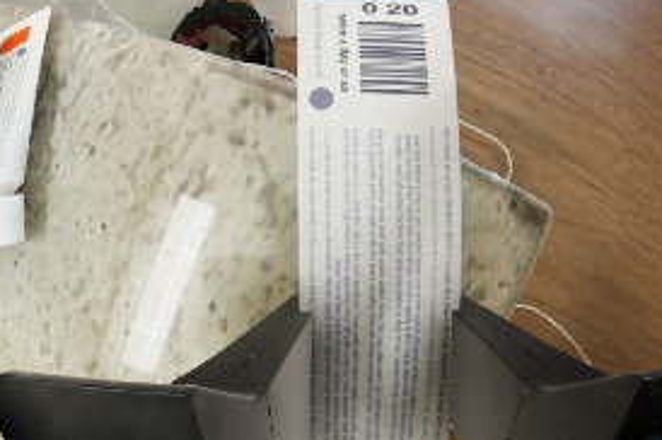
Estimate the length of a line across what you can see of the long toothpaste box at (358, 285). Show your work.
Physical span ≈ 3.4 cm
Edges: (299, 285), (460, 285)
Span in pixels = 460 - 299 = 161 px
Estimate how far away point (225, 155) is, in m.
0.148
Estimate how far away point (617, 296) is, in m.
0.953
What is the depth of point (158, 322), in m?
0.157
